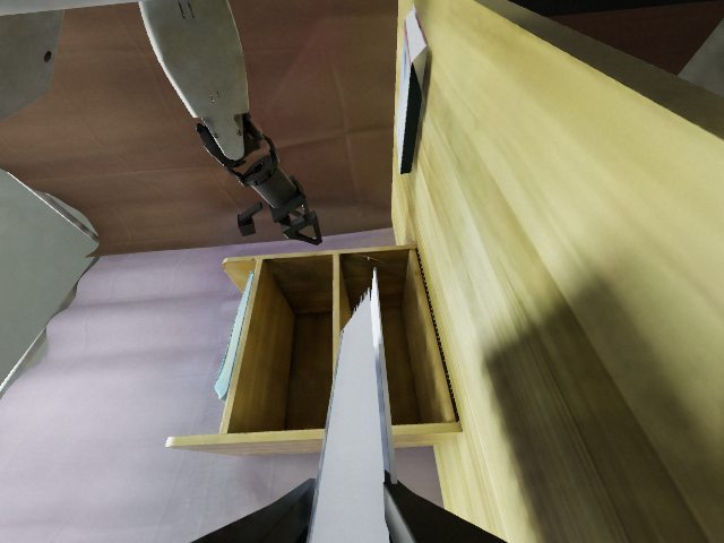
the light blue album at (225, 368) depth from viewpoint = 408 mm
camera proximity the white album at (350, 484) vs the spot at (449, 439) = the white album at (350, 484)
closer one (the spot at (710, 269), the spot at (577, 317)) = the spot at (710, 269)
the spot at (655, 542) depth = 107 mm
